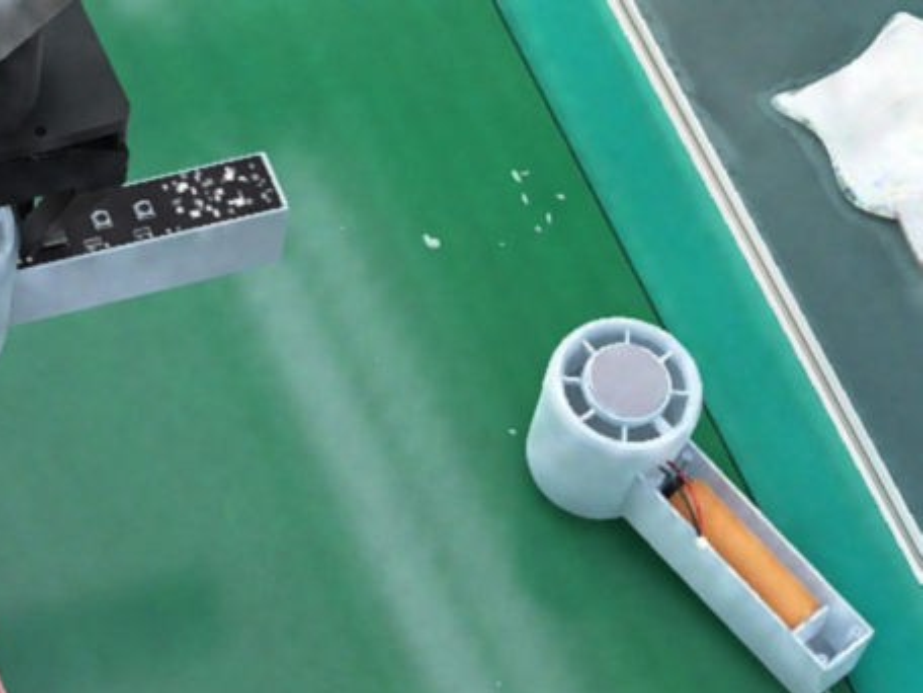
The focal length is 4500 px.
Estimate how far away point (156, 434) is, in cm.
167.7
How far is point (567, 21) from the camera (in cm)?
180.4
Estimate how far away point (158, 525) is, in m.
1.655
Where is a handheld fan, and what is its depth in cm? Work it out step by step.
Position in the image: (588, 428)
Endpoints: (552, 358), (856, 662)
Apparent span = sqrt((856 - 552)**2 + (662 - 358)**2) = 430 px
Actual span ~ 15.5 cm
Depth = focal length * actual span / apparent span = 4500 * 15.5 / 430 = 162.2 cm
